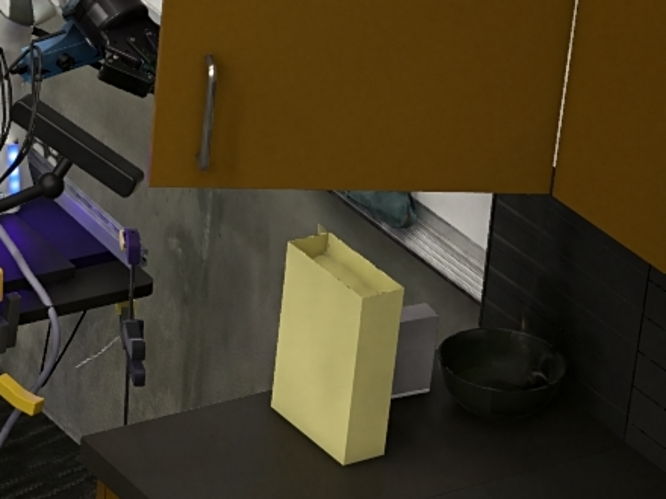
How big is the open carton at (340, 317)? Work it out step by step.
Real size ≈ 25.5 cm
Edge pixels: (326, 451), (348, 245)
Size in the image = √((348 - 326)² + (451 - 245)²) = 207 px
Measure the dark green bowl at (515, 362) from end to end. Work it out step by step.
Real size ≈ 15.8 cm
Edge pixels: (440, 374), (564, 374)
Size in the image = 564 - 440 = 124 px
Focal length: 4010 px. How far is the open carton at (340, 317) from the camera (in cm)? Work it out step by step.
Depth = focal length × real size / size in the image = 4010 × 25.5 / 207 = 494.0 cm
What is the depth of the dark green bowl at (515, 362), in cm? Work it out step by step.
Depth = focal length × real size / size in the image = 4010 × 15.8 / 124 = 511.0 cm
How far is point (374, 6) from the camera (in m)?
4.369
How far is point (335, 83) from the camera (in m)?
4.405
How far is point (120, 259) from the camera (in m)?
5.167
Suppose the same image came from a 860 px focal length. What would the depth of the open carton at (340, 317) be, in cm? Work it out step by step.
Depth = focal length × real size / size in the image = 860 × 25.5 / 207 = 105.9 cm
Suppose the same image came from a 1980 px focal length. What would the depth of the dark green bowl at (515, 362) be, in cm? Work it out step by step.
Depth = focal length × real size / size in the image = 1980 × 15.8 / 124 = 252.3 cm
